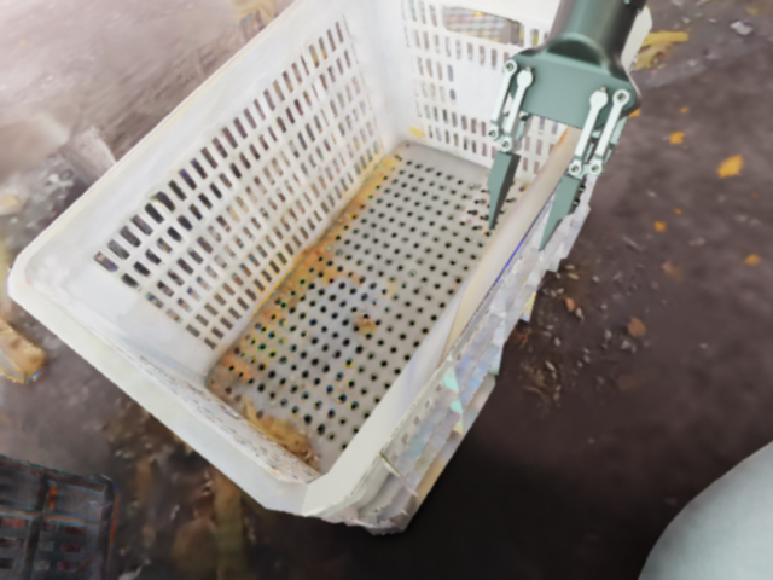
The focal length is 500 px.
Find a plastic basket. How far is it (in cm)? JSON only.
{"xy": [51, 268], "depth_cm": 43.3}
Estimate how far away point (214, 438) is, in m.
0.314
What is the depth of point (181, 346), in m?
0.599
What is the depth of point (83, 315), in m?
0.461
